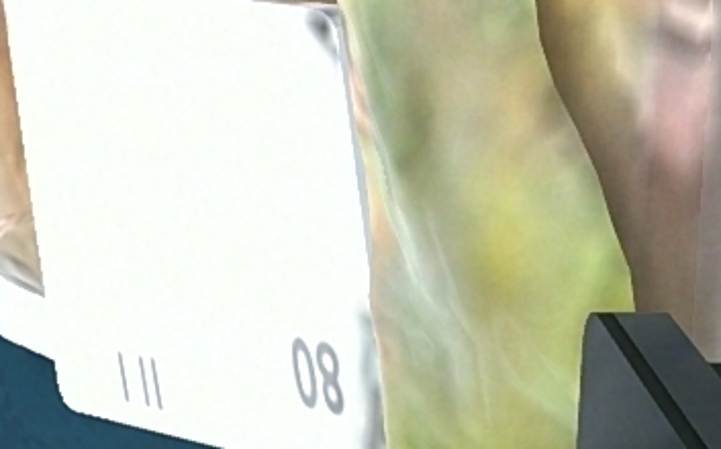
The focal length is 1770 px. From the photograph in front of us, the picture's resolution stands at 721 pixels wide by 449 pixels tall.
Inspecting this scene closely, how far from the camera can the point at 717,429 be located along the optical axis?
0.448 feet

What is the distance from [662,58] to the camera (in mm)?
196

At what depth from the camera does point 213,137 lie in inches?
9.60

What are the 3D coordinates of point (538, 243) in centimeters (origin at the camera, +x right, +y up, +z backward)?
(1.9, -0.2, -19.8)

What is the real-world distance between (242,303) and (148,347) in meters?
0.03

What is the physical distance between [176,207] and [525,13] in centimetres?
7.5

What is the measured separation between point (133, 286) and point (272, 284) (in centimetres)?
3.2

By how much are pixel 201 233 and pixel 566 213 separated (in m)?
0.07

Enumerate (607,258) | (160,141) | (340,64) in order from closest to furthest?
1. (607,258)
2. (340,64)
3. (160,141)

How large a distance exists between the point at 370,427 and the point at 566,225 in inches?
2.00

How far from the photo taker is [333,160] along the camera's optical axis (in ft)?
0.75

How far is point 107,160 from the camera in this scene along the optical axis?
10.36 inches

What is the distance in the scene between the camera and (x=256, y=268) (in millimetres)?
243

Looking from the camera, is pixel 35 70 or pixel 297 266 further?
pixel 35 70

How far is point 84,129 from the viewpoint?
266 mm

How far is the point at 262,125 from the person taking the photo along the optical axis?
0.774 feet

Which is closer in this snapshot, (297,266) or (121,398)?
(297,266)

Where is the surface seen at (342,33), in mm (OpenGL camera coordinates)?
(-2, 24, -223)

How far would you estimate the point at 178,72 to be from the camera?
9.71 inches

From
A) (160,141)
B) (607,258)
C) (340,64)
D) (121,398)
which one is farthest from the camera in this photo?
(121,398)

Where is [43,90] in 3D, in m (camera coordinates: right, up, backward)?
(-0.049, 0.021, -0.272)

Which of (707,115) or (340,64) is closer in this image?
(707,115)

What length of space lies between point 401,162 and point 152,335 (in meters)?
0.07
